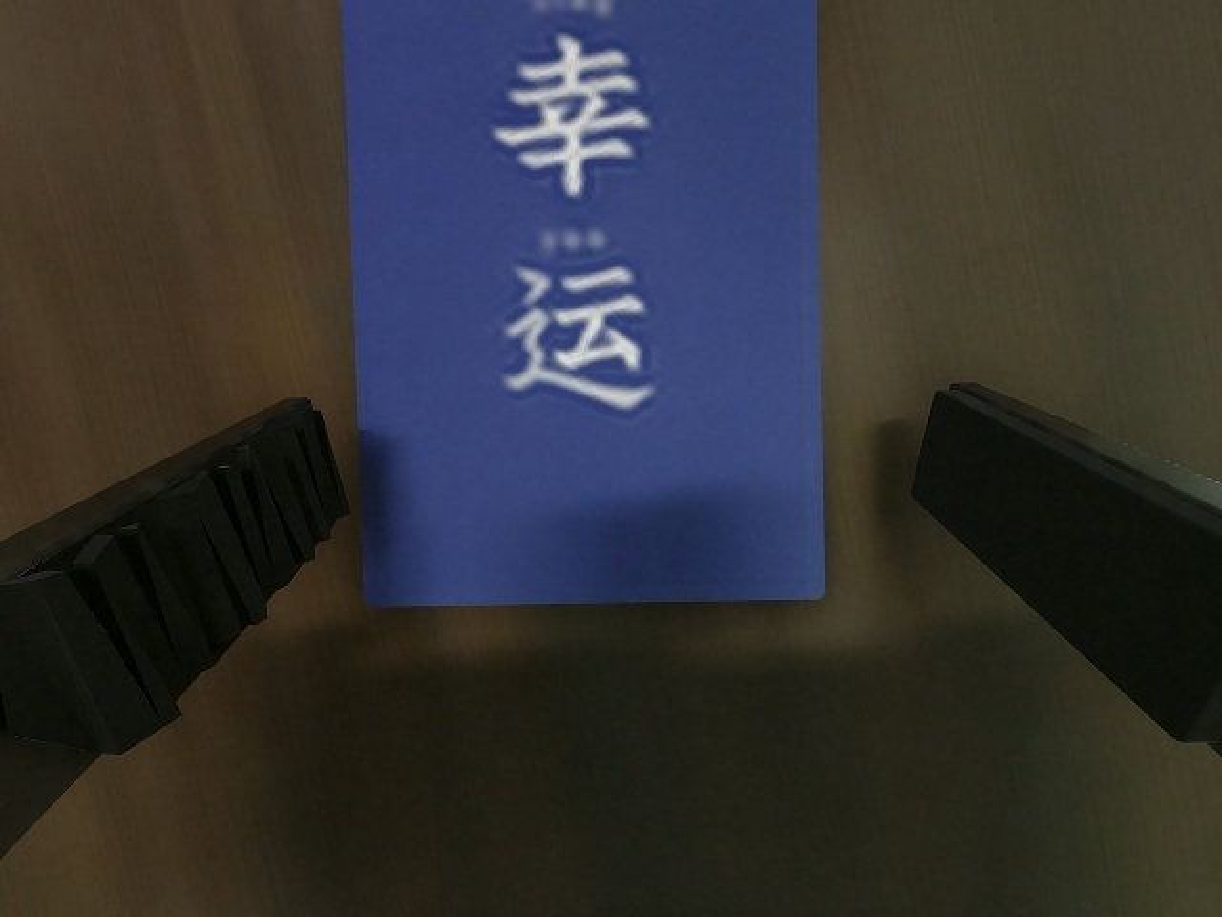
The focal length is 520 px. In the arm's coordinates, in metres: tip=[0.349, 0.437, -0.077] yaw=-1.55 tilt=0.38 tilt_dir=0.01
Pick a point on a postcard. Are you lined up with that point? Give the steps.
Postcard: pixel (667, 369)
Where the gripper would land: (626, 448)
Error right in the picture: about 0.008 m
Error up in the picture: about 0.015 m
Picture right, in the arm's axes = (cos(yaw), sin(yaw)) = (cos(-1.55), sin(-1.55)) = (0.021, -1.000)
Picture up, in the arm's axes = (-sin(yaw), cos(yaw)) = (1.000, 0.021)
Move = error right * picture right + error up * picture up = 0.008 * (0.021, -1.000) + 0.015 * (1.000, 0.021) = (0.015, -0.008) m
Target = tip + move = (0.349, 0.437) + (0.015, -0.008) = (0.364, 0.429) m
Length of the move = sqrt(0.015^2 + (-0.008)^2) = 0.017 m
Lined up (within 0.02 m)? 0.017 < 0.02, so yes
